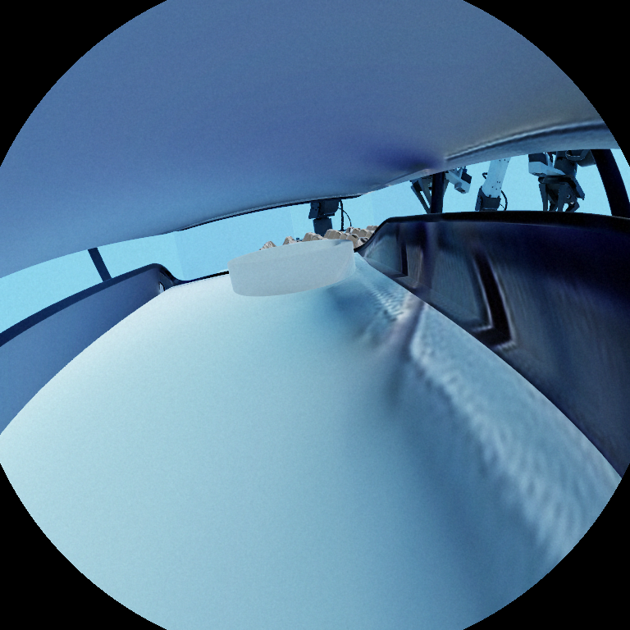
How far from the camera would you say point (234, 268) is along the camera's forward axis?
136 millimetres

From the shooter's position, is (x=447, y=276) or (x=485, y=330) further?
(x=447, y=276)

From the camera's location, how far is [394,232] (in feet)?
0.644

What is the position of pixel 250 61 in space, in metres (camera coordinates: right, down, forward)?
(-0.008, -0.032, 0.017)

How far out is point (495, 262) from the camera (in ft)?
0.273

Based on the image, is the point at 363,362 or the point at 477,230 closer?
the point at 363,362

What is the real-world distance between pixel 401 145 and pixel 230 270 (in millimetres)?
119

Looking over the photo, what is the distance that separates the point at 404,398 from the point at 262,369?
0.039 meters

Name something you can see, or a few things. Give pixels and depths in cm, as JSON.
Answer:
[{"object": "whitish-grey rounded block", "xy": [306, 273], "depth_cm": 12.6}]

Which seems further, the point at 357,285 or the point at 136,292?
the point at 136,292

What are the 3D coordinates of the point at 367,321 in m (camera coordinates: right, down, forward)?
(0.019, 0.002, 0.084)

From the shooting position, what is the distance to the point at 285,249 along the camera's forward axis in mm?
197

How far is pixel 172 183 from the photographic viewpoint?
0.063 m

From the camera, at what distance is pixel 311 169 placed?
9.2 cm

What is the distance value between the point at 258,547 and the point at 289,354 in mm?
53

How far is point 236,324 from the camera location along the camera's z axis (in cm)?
10.0

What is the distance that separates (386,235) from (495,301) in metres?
0.147

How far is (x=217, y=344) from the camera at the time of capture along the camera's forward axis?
84mm
